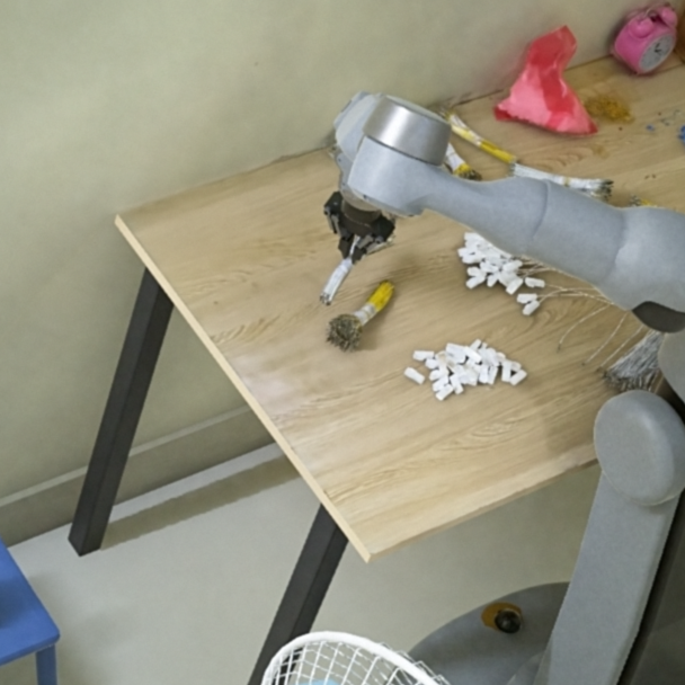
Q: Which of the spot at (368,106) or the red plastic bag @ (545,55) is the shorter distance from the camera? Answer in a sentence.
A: The spot at (368,106) is closest.
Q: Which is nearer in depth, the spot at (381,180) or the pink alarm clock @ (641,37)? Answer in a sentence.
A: That's the spot at (381,180).
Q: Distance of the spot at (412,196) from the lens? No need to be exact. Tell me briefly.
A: Maybe 2.8 metres.
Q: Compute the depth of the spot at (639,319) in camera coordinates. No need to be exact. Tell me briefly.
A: Looks like 2.9 metres.
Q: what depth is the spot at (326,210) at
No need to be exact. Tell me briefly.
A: Estimated at 3.3 metres.
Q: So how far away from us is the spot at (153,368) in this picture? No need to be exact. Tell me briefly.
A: Close to 3.7 metres.
